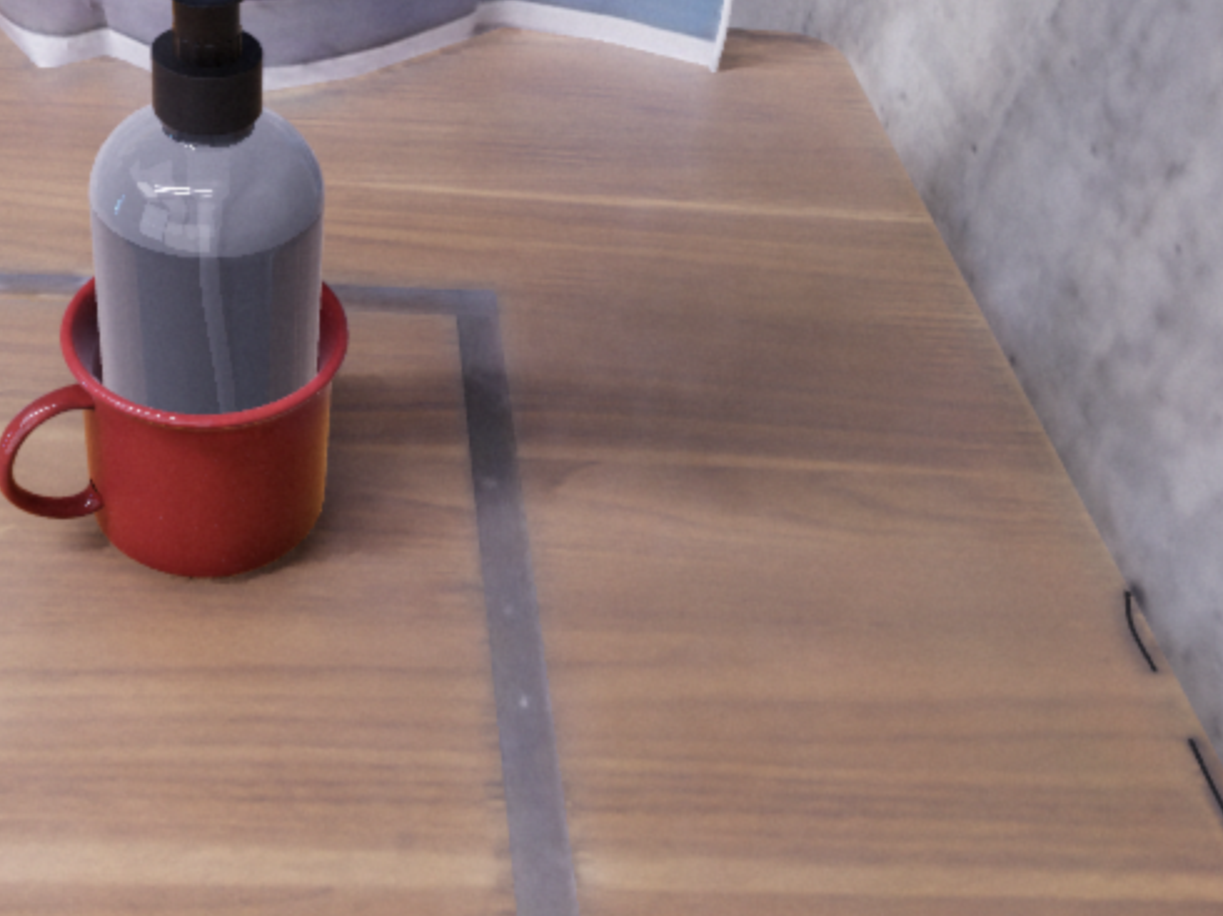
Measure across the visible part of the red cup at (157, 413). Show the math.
Physical span ≈ 9.2 cm
Edge pixels: (42, 395), (326, 441)
Span in the image = √((326 − 42)² + (441 − 395)²) = 288 px
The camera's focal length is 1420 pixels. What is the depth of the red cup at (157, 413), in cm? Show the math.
Distance from the camera = focal length × physical span ÷ span in the image = 1420 × 9.2 ÷ 288 = 45.4 cm
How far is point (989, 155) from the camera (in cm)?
64.9
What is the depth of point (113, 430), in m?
0.444
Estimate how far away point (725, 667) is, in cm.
47.3
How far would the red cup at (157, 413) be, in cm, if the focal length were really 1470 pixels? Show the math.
Distance from the camera = focal length × physical span ÷ span in the image = 1470 × 9.2 ÷ 288 = 47.0 cm
